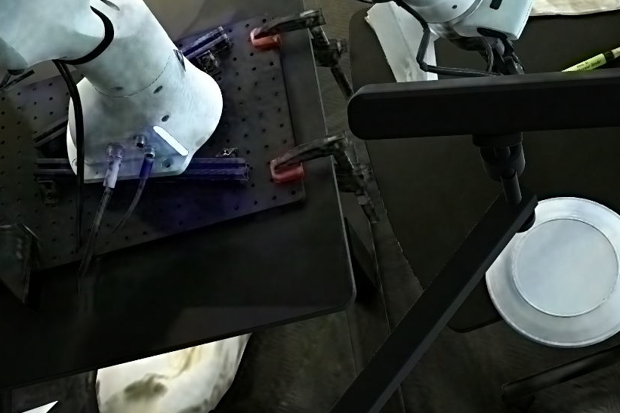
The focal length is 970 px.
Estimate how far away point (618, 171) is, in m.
1.22
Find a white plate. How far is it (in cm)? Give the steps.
Pixel: (544, 277)
Endpoints: (527, 338), (618, 215)
Size in pixels = sqrt((618 - 527)**2 + (338 - 215)**2) = 153 px
Real size ~ 18.9 cm
Depth = focal length * real size / size in pixels = 970 * 18.9 / 153 = 119.8 cm
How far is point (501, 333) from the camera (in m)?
1.85
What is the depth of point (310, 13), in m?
1.32
